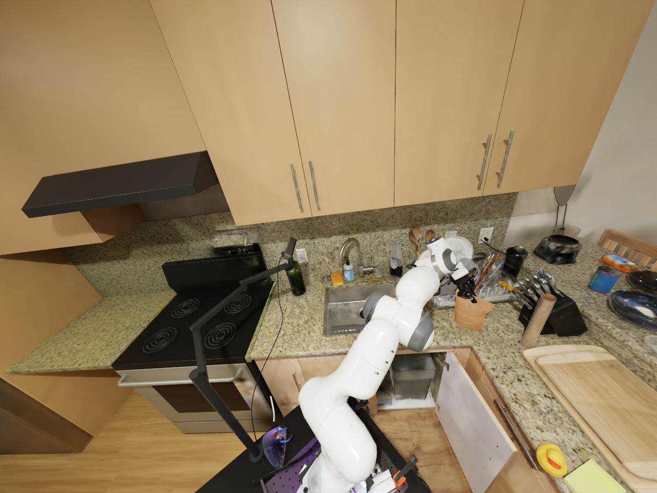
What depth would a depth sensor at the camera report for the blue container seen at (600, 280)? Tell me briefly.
Maybe 98.1 cm.

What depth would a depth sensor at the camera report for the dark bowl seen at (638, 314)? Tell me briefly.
Maybe 88.0 cm.

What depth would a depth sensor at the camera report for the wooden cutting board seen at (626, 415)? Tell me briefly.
Maybe 68.5 cm.

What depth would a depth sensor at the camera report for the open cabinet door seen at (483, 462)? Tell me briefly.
Maybe 95.5 cm.

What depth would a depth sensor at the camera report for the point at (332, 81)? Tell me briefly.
Maybe 78.1 cm.

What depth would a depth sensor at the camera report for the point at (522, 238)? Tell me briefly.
Maybe 141.8 cm.

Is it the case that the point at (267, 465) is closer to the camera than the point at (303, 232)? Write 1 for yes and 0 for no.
1

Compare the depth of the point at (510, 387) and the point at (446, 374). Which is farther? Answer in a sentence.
The point at (446, 374) is farther.

